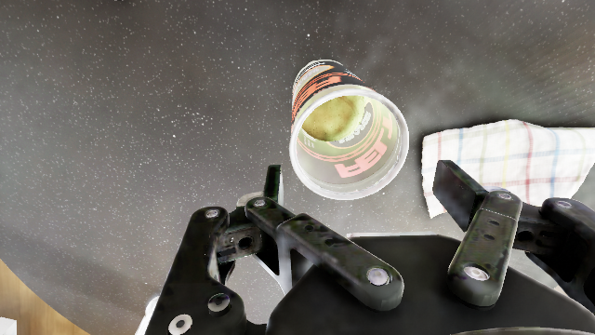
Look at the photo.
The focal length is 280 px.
Is the point at (263, 77) to your left, gripper-wise? Answer: yes
Would moving the gripper 11 cm in its pointing direction leave it still before the clear tube located at (330, 171)? Answer: no
From the fingertips, how far forward (along the gripper axis) is the point at (53, 13)? Tell me briefly. Answer: Something like 22.9 cm.
Do I correct left or right to get aligned with the point at (498, 101)? Tell me briefly. Answer: Right, I think.
In the end effector frame, what up/down move lines me up with the clear tube located at (330, 171)? Answer in a sentence. Answer: You need 2.9 cm down.
how to center the jaws on the point at (53, 13)? left or right, up or down, how much
Tell me briefly. Answer: Just 32.3 cm to the left and 9.6 cm up.
on the wrist cam picture how far up or down is the point at (263, 77) from where the fingers aim
Answer in a sentence. Answer: You need 2.3 cm up.
